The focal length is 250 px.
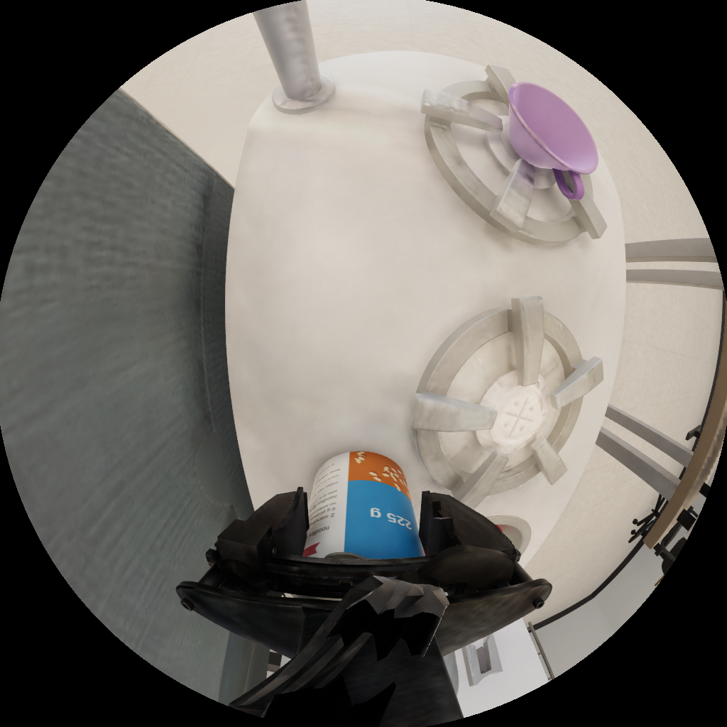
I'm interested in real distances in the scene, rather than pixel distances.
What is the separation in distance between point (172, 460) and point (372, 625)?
19.4 centimetres

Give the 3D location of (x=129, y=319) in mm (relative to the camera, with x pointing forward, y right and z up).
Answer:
(98, -131, 24)

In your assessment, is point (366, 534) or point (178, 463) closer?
point (366, 534)

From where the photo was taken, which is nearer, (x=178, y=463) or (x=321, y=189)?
(x=321, y=189)

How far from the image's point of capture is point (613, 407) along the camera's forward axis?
0.44 meters

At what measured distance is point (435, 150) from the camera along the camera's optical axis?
0.10 metres

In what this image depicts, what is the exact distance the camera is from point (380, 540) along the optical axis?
83 mm

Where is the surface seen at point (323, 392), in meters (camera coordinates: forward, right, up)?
(0.139, -0.022, -0.016)

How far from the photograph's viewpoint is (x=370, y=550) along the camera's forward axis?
77mm

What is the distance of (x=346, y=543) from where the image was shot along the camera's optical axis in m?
0.08

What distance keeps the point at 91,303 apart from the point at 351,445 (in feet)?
0.54

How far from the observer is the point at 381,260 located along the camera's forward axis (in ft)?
0.40

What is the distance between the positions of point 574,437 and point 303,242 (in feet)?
0.79

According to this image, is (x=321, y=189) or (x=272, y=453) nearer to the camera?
(x=321, y=189)

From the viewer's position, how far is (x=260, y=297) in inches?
4.95

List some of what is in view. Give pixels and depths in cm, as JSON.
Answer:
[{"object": "purple cup", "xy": [549, 147], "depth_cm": 8.7}]

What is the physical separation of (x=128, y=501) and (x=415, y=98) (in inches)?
11.68

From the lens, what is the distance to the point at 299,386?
0.14 meters
